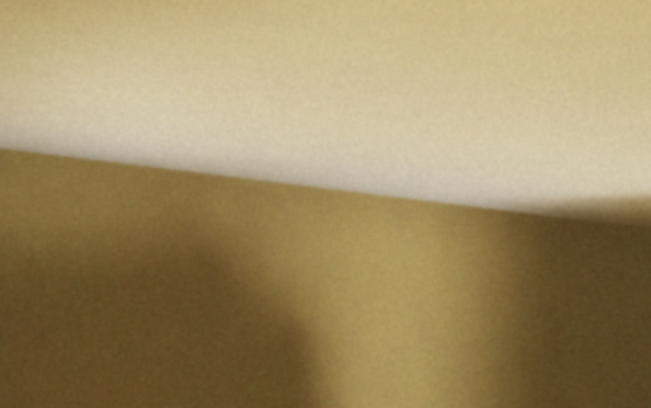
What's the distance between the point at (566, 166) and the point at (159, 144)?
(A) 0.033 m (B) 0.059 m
B
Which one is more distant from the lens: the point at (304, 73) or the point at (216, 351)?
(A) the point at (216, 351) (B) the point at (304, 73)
A
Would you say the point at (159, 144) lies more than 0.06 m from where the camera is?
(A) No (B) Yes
B
